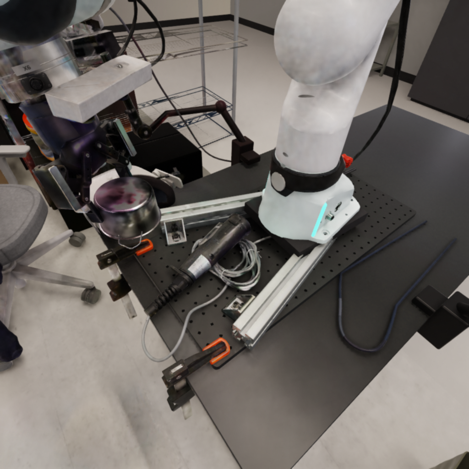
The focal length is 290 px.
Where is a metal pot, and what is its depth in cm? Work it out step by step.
Location: (122, 209)
Edges: (104, 220), (156, 202)
Size in the image = √((156 − 104)² + (220 − 202)²) = 55 px
True size ≈ 7.8 cm
Distance = focal length × true size / size in the image = 290 × 7.8 / 55 = 41.1 cm
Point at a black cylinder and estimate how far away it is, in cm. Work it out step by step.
Location: (202, 254)
Edges: (151, 302), (244, 218)
Size in the image = √((244 − 151)² + (302 − 218)²) = 125 px
True size ≈ 23.1 cm
Distance = focal length × true size / size in the image = 290 × 23.1 / 125 = 53.6 cm
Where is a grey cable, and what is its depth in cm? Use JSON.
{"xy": [245, 244], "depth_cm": 58.8}
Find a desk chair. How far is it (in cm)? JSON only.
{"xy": [19, 226], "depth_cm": 100.5}
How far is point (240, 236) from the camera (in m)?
0.575
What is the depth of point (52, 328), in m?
1.210
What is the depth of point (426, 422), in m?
1.020
